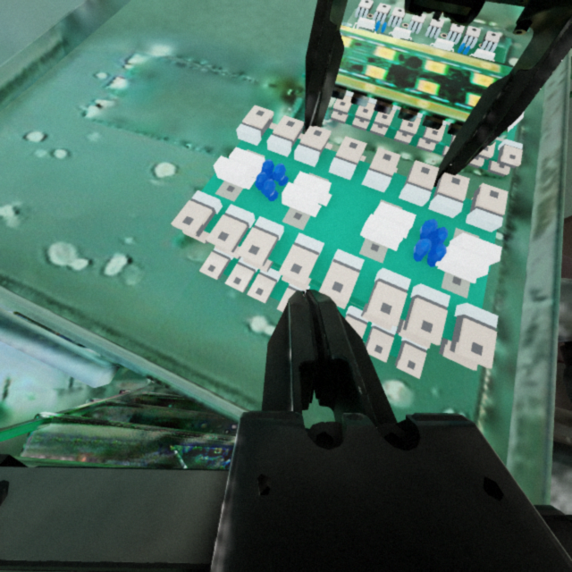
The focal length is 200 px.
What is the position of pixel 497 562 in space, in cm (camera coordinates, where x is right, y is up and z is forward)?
(2.0, -2.6, 1.8)

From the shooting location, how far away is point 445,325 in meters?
0.096

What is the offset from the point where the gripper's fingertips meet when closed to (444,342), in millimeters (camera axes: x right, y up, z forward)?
(68, -24, -11)

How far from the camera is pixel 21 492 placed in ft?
0.093

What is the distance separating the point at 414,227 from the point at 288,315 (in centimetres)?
9.2

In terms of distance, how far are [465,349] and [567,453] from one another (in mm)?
391

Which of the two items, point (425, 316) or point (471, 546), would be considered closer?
point (471, 546)

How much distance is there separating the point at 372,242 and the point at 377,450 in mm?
102

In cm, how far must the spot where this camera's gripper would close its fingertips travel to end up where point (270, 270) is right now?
4.6

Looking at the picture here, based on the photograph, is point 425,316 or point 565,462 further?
point 565,462

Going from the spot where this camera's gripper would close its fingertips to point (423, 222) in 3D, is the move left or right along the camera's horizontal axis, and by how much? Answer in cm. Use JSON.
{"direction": "right", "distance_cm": 6.8}

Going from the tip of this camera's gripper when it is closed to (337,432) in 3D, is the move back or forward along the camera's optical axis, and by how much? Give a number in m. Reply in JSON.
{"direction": "back", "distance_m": 0.080}

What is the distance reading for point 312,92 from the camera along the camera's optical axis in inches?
4.51

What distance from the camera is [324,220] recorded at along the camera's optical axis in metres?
0.114

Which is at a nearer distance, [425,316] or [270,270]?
[425,316]

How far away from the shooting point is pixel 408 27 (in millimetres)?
232

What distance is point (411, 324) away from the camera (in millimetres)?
90

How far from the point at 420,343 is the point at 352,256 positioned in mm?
53

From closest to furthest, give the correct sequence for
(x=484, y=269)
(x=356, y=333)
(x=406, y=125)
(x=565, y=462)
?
1. (x=356, y=333)
2. (x=484, y=269)
3. (x=406, y=125)
4. (x=565, y=462)

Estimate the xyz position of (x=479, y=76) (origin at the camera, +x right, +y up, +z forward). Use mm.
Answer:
(175, 190, 178)

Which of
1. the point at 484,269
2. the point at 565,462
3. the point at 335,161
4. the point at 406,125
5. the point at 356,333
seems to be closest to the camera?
the point at 356,333

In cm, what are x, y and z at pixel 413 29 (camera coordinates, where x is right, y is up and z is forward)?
(15.0, 30.3, 23.2)

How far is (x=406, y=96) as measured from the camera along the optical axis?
0.556 ft

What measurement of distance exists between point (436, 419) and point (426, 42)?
392mm

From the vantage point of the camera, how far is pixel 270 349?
6.8 centimetres

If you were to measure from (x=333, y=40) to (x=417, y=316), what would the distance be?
0.478 ft

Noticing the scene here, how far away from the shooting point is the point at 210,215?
4.31 inches
